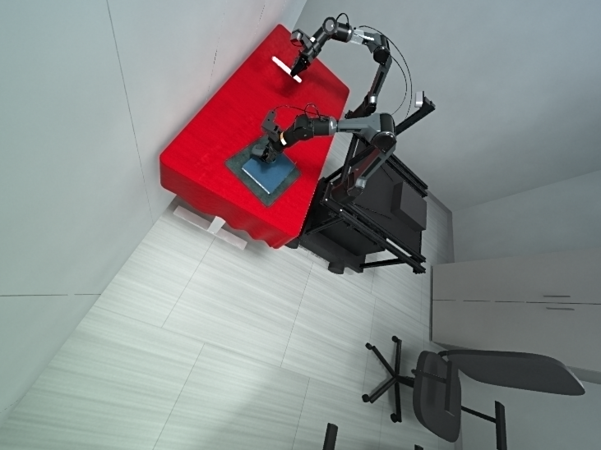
> Relative to the camera, is the surface at (208, 365) farther off than the surface at (362, 394)? Reply YES or NO.
NO
> Are the camera and the surface at (276, 129) separated by more than 3.3 ft? Reply YES or NO.
NO
> Camera-to-surface at (118, 404) range? I need it in feet. Reply in plain English.
3 ft from the camera.
